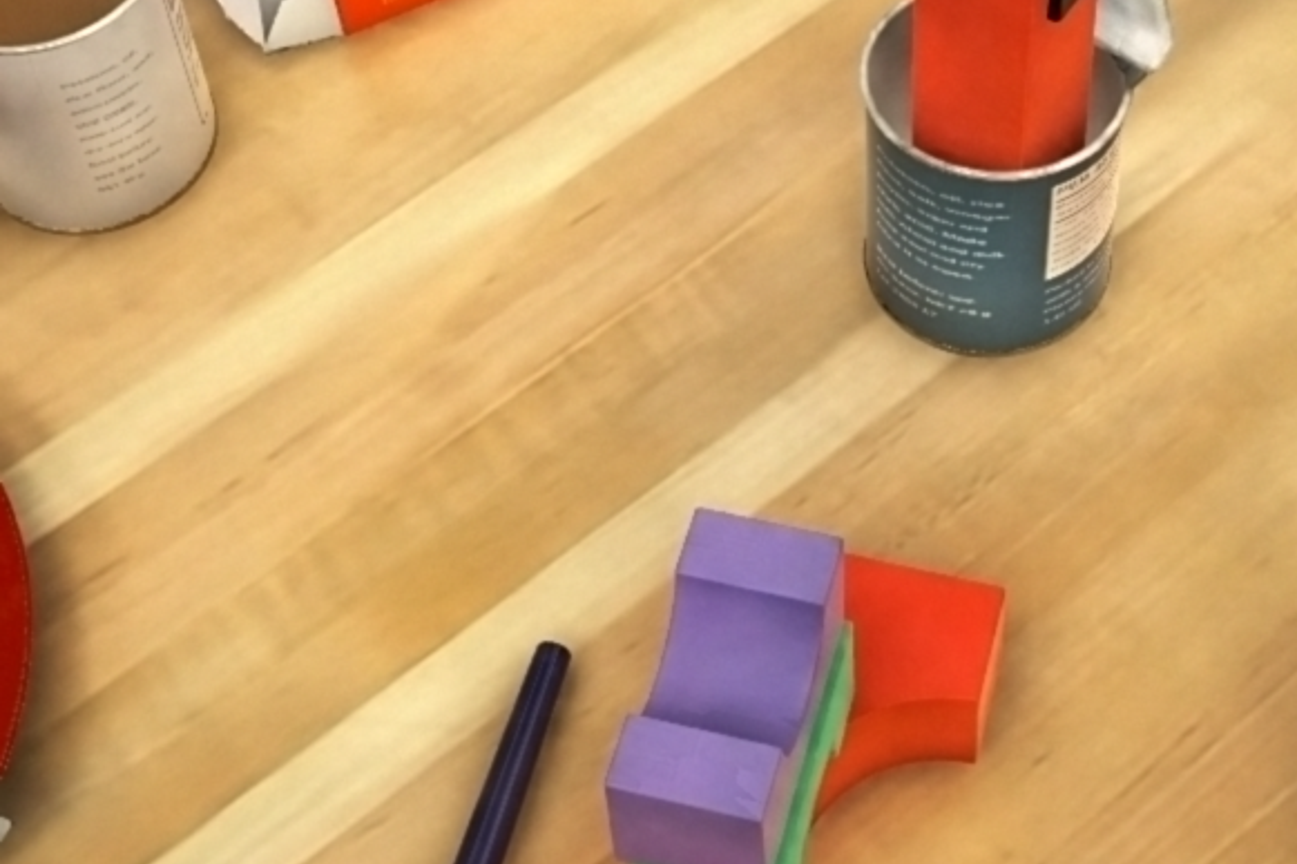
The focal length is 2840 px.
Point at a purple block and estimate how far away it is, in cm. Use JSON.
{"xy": [711, 684], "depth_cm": 67.3}
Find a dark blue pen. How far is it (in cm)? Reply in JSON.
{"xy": [519, 742], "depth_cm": 75.2}
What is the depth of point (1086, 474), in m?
0.816
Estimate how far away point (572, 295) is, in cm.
85.7
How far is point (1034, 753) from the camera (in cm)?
76.1
